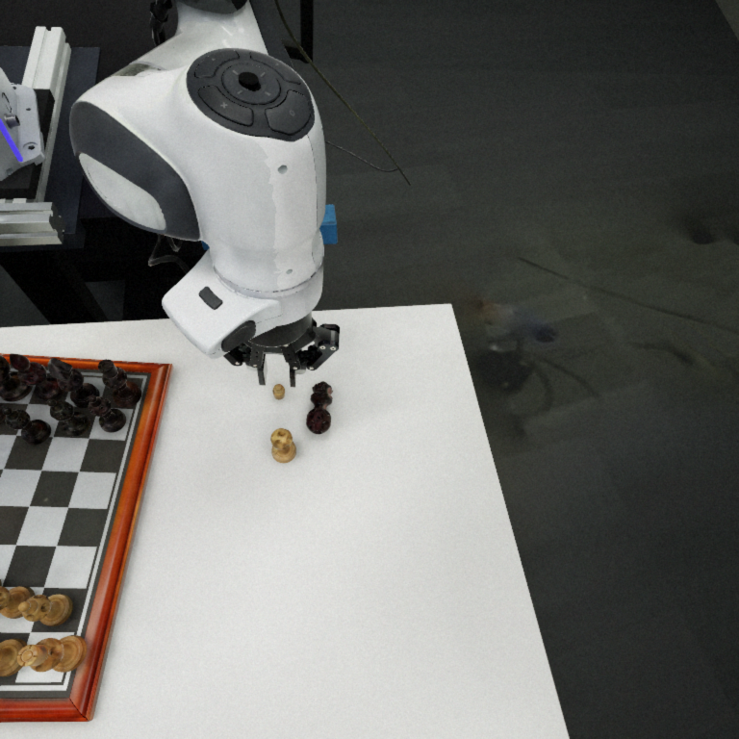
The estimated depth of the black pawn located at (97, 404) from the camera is 20.2 inches.
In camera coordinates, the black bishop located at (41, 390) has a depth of 21.9 inches.
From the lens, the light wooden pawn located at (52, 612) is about 17.7 inches away.
